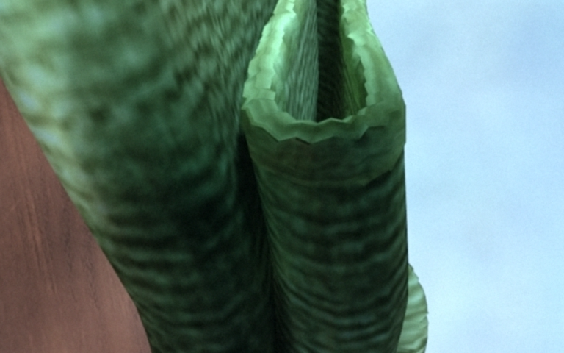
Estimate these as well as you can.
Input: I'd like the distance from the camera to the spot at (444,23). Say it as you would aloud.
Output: two hundred seventy-eight millimetres
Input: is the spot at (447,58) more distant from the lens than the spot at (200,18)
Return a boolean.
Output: true
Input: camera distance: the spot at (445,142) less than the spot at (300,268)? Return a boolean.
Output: false
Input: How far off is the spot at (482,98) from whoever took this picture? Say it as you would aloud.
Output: two hundred sixty-six millimetres
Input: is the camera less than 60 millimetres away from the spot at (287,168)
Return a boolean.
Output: true
